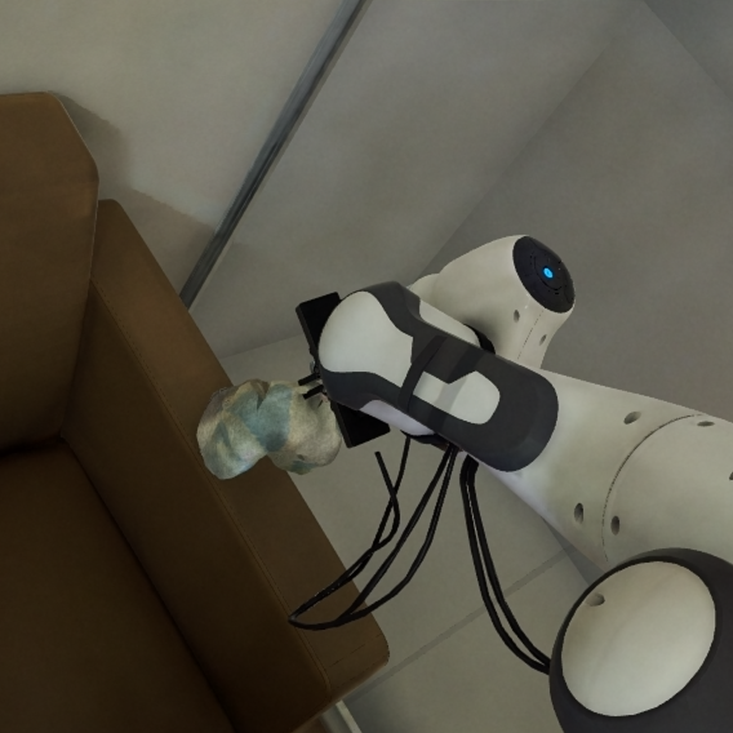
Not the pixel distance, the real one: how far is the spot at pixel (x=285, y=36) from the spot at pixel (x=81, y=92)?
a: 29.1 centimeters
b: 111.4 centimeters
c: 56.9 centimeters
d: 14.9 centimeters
a
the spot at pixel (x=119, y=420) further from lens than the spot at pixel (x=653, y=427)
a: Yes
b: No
a
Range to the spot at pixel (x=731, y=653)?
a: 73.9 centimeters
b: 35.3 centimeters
b
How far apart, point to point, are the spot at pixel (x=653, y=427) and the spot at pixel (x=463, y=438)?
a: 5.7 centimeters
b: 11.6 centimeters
b
